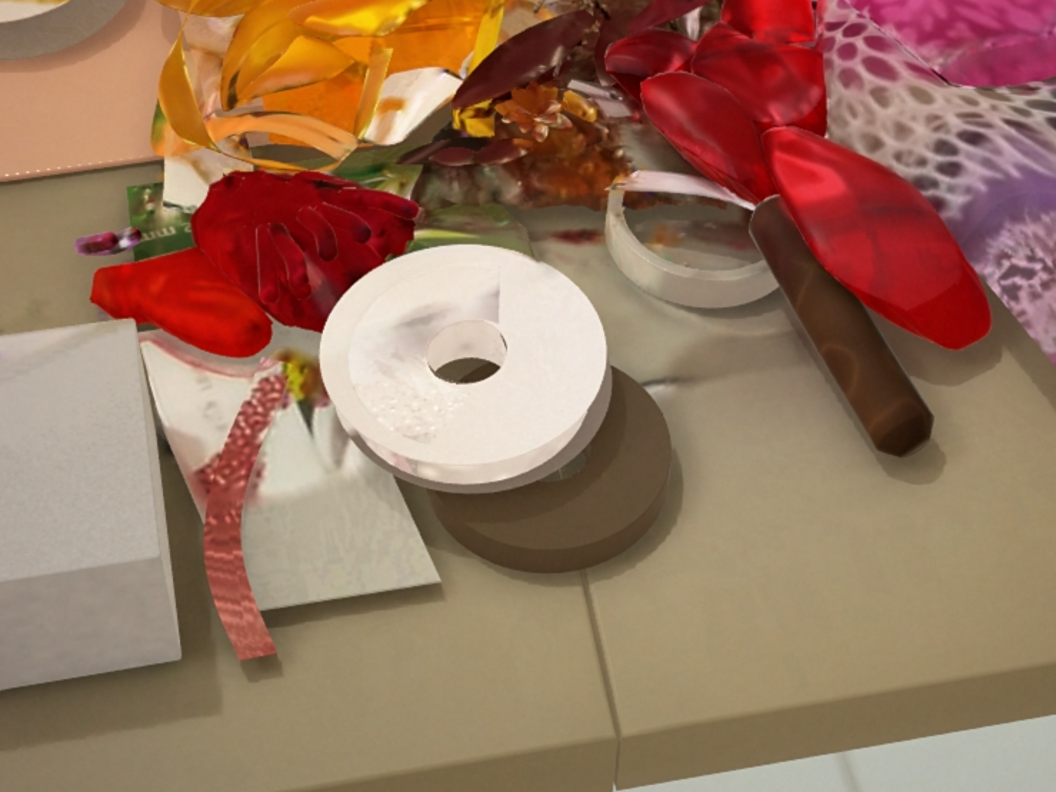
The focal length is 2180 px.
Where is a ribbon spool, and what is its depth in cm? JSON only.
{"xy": [536, 426], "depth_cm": 85.2}
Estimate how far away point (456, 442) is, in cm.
84.5
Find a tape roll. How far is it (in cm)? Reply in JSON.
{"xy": [656, 282], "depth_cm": 95.1}
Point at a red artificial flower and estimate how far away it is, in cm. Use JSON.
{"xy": [266, 245], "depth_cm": 89.6}
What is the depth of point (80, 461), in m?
0.796
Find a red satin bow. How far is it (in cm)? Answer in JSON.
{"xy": [743, 140], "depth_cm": 95.2}
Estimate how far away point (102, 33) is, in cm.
102.6
